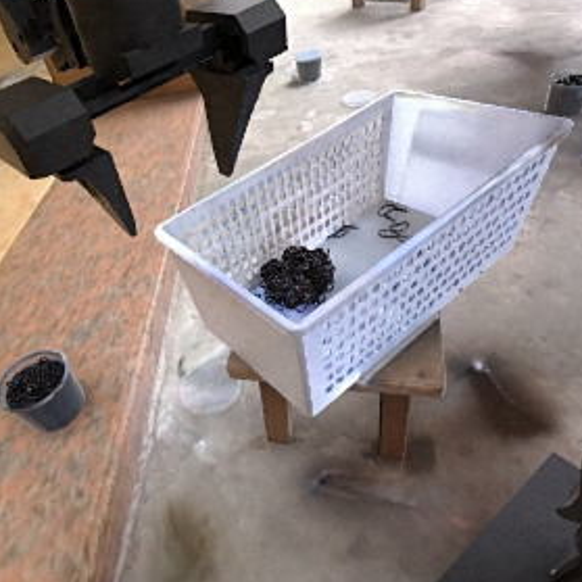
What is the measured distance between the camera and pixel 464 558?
0.802 feet

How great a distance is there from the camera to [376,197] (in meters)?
0.503

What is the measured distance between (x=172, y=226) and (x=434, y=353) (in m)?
0.228

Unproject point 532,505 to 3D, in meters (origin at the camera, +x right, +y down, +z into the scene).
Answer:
(0.135, 0.134, 0.266)

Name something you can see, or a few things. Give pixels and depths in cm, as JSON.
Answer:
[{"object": "clear cup", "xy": [65, 395], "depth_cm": 39.2}, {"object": "white basket", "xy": [474, 176], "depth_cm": 43.5}]

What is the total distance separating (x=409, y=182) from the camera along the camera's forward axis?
1.597ft

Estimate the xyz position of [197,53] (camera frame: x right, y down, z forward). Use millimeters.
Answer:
(-66, -138, 269)

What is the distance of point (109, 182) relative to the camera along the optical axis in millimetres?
232

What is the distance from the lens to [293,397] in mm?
312

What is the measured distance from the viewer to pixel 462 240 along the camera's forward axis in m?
0.340

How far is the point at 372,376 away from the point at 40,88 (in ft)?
0.925

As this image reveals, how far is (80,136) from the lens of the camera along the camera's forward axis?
0.203 meters

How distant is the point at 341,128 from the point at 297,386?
0.249 metres

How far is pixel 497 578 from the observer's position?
237mm
